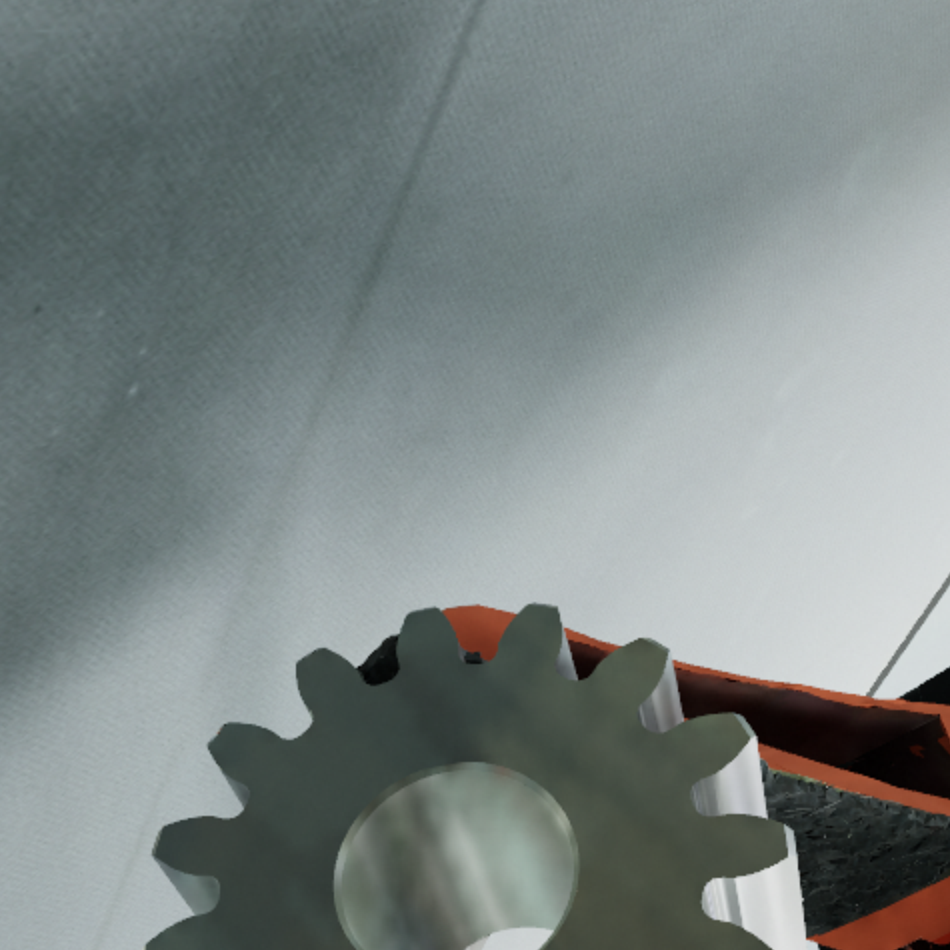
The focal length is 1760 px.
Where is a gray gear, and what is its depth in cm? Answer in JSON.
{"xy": [681, 857], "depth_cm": 10.9}
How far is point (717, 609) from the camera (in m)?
0.52
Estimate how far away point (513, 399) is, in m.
0.32
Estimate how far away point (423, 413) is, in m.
0.29
